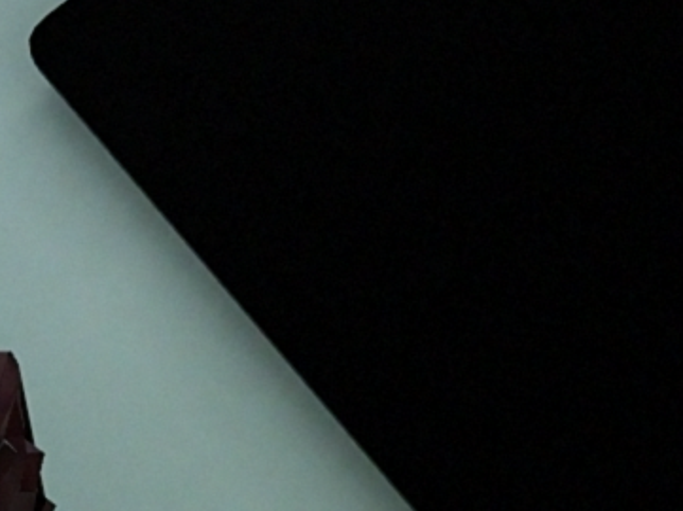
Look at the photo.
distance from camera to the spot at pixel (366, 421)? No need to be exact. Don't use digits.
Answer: Nineteen centimetres.
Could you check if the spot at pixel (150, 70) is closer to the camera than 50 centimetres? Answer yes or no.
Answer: Yes.
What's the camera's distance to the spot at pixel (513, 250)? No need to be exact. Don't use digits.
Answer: Twenty-one centimetres.
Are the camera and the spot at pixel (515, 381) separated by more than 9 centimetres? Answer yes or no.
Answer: Yes.
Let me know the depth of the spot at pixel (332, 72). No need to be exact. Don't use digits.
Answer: Twenty-two centimetres.
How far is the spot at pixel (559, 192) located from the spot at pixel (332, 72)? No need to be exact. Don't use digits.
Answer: Four centimetres.
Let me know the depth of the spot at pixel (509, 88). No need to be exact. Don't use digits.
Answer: Twenty-two centimetres.
